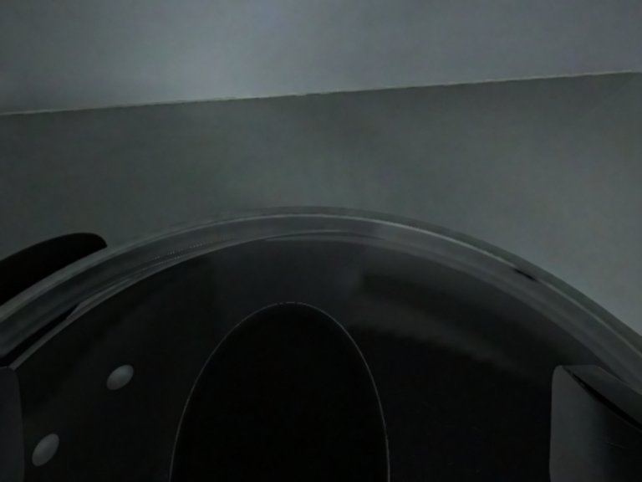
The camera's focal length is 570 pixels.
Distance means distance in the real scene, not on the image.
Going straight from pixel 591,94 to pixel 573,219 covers 16 centimetres.
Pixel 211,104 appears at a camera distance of 48 centimetres.
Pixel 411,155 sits 42 centimetres from the camera.
